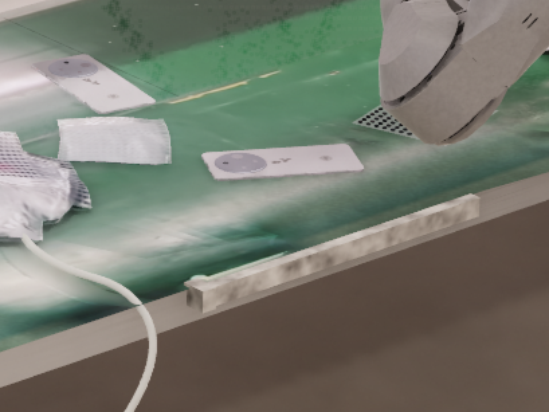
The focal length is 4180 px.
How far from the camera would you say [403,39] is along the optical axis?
3936mm

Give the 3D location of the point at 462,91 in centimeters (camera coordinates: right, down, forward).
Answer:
(17.5, -10.6, 390.4)

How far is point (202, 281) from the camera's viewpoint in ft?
13.37

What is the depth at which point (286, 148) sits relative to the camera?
439.5cm

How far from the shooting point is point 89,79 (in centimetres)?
455.8

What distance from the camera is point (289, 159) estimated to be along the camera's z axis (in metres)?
4.37

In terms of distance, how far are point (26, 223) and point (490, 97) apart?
531 mm

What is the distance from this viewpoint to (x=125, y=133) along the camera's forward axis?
441.5cm

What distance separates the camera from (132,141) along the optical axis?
14.406 feet

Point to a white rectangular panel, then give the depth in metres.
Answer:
[101, 95], 4.515 metres

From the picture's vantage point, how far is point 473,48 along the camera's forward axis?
12.757 feet

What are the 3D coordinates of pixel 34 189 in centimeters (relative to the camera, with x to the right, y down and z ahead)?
(-24.2, -1.6, 421.0)
